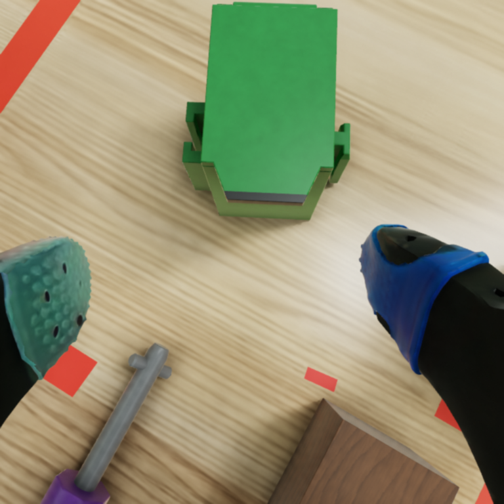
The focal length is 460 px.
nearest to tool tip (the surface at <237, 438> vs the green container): green container
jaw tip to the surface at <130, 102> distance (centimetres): 15.7
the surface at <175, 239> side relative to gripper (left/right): left
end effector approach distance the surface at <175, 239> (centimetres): 8.9
